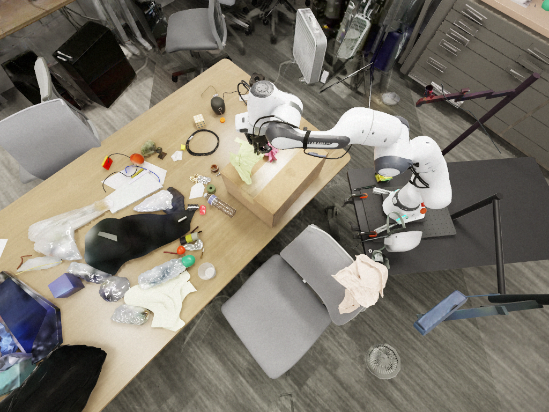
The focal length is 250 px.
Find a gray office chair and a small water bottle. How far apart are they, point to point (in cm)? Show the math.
Gray office chair: pixel (267, 307), depth ≈ 145.8 cm
Small water bottle: pixel (223, 209), depth ≈ 142.3 cm
Gap in the image plane ≈ 62.3 cm
Depth gap = 145.8 - 142.3 = 3.5 cm
Distance = sqrt(gap in the image plane^2 + depth gap^2) = sqrt(62.3^2 + 3.5^2) = 62.4 cm
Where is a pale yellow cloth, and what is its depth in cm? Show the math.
Position in the image: (167, 301)
Opposite edges: (157, 285), (170, 329)
Size in pixels = sqrt((170 - 157)^2 + (329 - 285)^2) = 46 px
Physical size ≈ 22.9 cm
Depth = focal length * physical size / size in pixels = 250 * 22.9 / 46 = 124.5 cm
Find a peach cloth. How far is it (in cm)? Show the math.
Position in the image: (366, 279)
Opposite edges: (343, 286), (387, 276)
Size in pixels = sqrt((387 - 343)^2 + (286 - 276)^2) = 45 px
Physical size ≈ 18.3 cm
Depth = focal length * physical size / size in pixels = 250 * 18.3 / 45 = 101.7 cm
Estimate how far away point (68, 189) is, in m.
1.50
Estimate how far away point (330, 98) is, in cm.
269.0
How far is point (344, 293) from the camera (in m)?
1.10
